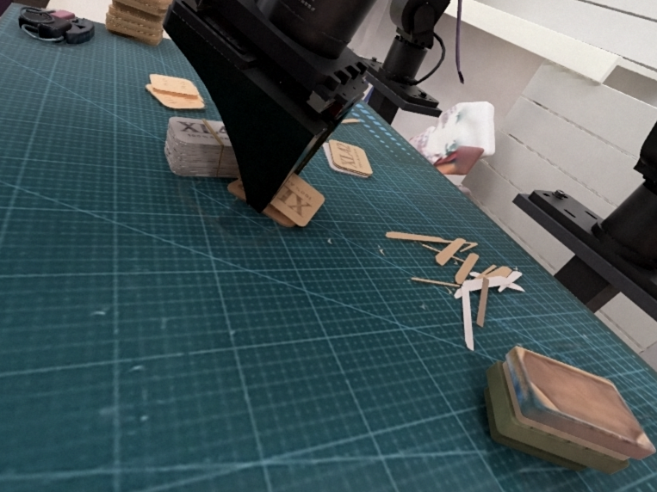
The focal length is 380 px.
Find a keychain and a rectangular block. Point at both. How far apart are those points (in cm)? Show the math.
Keychain: pixel (52, 26), depth ≈ 38.0 cm
Rectangular block: pixel (539, 396), depth ≈ 16.1 cm
Offset in the image plane ≈ 44.3 cm
Depth offset = 38.0 − 16.1 = 21.9 cm
Distance = √(offset in the image plane² + depth offset²) = √(44.3² + 21.9²) = 49.4 cm
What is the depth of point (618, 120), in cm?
105.2
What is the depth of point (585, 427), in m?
0.157
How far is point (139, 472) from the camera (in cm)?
12.8
